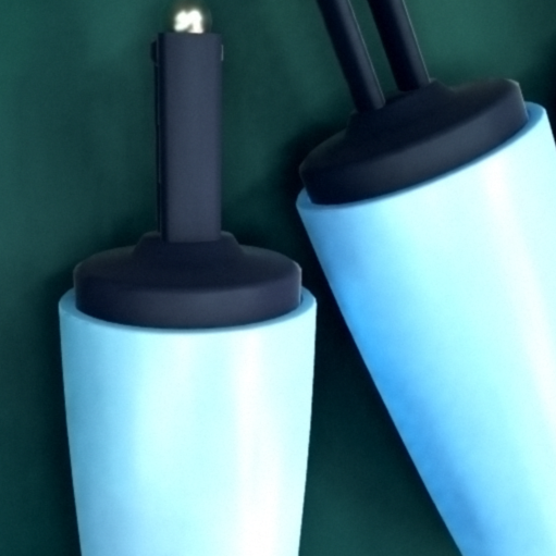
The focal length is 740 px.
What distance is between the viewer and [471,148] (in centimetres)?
10.4

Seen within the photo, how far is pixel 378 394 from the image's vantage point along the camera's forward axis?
5.91 inches

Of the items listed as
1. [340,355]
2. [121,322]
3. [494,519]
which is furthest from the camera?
[340,355]

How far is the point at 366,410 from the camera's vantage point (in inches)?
5.91

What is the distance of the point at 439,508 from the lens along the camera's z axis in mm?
137

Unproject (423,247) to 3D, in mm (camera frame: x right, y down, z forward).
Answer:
(20, -4, 105)

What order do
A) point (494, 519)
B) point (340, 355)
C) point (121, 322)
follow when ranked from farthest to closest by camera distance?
1. point (340, 355)
2. point (494, 519)
3. point (121, 322)

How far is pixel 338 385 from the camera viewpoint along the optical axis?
5.81 inches

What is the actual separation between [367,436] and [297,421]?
0.146 ft

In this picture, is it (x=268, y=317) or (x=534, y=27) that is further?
(x=534, y=27)

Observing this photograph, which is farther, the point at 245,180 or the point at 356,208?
the point at 245,180

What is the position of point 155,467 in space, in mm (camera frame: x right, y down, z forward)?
(-17, 27, 102)

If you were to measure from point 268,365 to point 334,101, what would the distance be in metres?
0.06

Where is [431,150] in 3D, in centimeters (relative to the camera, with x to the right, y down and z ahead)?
(2.1, -1.7, 10.3)

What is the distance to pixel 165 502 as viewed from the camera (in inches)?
4.05

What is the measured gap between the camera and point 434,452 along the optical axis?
12.4cm

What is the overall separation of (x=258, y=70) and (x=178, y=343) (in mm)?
58

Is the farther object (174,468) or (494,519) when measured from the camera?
(494,519)

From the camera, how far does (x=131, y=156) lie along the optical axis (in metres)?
0.13

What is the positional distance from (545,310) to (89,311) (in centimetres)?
6.6

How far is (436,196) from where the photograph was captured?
0.336 ft

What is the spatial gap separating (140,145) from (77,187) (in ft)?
0.04
